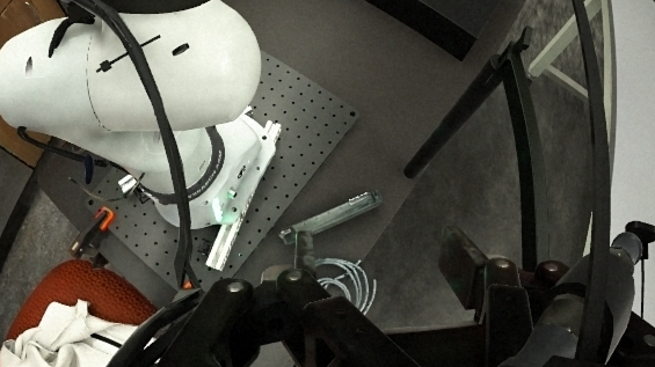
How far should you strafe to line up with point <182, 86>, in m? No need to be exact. Left: 0.12 m.
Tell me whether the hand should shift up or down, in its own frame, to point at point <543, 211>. Down.
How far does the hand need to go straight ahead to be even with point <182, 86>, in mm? 116 mm.
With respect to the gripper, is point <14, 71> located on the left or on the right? Left.
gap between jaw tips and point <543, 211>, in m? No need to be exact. 0.21 m.
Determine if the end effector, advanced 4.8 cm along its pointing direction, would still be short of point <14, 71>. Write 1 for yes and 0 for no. 1
